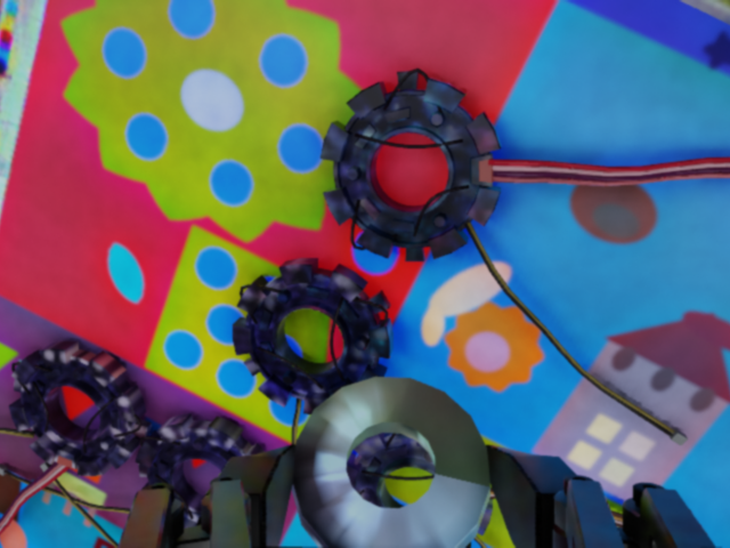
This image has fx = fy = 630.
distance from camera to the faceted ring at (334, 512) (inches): 7.1
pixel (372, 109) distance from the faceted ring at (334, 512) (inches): 5.1
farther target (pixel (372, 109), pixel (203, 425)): pixel (203, 425)
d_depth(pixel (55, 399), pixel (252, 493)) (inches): 6.1
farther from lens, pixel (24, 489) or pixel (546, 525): pixel (24, 489)
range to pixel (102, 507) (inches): 11.7
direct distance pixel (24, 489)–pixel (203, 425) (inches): 4.1
